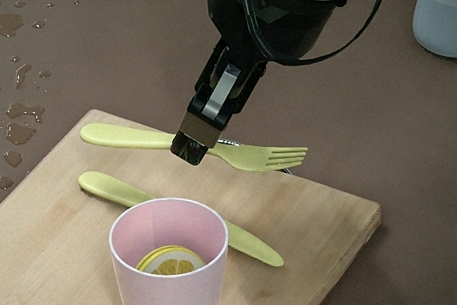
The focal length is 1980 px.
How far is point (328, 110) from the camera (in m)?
1.501
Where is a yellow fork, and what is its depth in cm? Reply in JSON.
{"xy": [256, 160], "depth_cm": 134.5}
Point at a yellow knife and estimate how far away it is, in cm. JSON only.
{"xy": [124, 191], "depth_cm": 140.2}
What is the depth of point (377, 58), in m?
1.549
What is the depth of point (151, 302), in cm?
123.9
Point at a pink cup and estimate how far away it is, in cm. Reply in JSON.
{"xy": [165, 304], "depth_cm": 123.7}
